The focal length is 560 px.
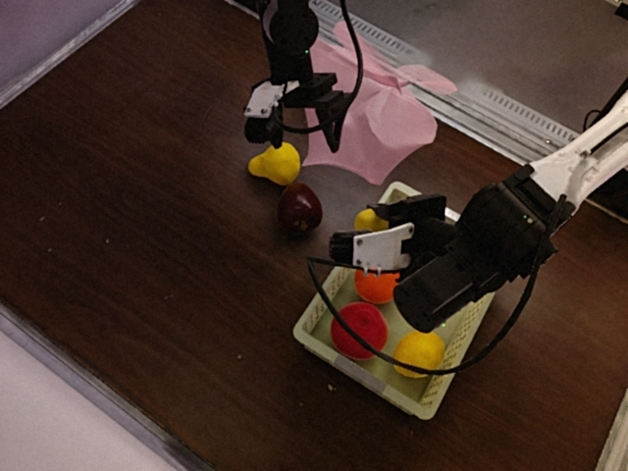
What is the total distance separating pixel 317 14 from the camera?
1.136 m

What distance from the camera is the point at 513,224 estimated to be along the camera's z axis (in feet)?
1.649

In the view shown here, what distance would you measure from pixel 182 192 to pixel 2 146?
31.6 centimetres

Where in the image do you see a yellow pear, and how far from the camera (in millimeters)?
[279, 168], 890 millimeters

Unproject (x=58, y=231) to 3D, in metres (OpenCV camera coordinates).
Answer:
(-0.401, -0.007, 0.874)

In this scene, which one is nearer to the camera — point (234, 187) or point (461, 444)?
point (461, 444)

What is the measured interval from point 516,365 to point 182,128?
67.5 centimetres

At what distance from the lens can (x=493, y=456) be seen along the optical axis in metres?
0.766

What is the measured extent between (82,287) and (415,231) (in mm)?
510

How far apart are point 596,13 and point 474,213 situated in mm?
941

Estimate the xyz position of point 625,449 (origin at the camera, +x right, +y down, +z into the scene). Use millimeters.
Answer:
(462, 318, 825)

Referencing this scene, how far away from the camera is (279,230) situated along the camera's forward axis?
90.4 cm

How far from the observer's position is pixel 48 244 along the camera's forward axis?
86.2 cm

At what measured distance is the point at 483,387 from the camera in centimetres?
81.0

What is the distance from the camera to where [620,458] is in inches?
32.25

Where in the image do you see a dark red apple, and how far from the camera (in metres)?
[301,206], 0.845 metres

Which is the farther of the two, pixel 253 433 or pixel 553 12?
pixel 553 12

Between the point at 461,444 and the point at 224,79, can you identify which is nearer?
the point at 461,444

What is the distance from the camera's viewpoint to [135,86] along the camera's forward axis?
1017mm
